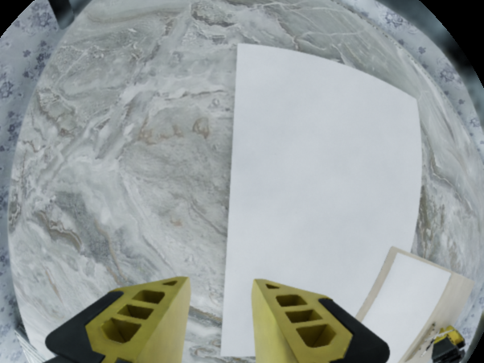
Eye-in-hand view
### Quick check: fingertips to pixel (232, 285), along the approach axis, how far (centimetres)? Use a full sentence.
Only counting the approach direction, pixel (232, 285) is forward of the fingertip plane by 4.6 cm.

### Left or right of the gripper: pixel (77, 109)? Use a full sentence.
With respect to the fingers, pixel (77, 109) is located on the left.

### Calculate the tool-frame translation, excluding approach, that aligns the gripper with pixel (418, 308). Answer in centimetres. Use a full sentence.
To line the gripper up with pixel (418, 308) in its own frame, it should move 28.8 cm right and 12.7 cm down.

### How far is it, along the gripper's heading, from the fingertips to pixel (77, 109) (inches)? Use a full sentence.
Only counting the approach direction, pixel (77, 109) is forward of the fingertip plane by 3.3 in.

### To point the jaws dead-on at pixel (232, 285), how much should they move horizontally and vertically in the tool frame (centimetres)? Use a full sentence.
Aligning the claw with pixel (232, 285) in gripper coordinates takes 0.7 cm right and 4.4 cm down.

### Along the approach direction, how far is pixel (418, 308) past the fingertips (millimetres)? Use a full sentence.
Along the tool axis, pixel (418, 308) sits beyond the tool tip by 25 mm.

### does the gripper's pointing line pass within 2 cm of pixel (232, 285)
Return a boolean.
False

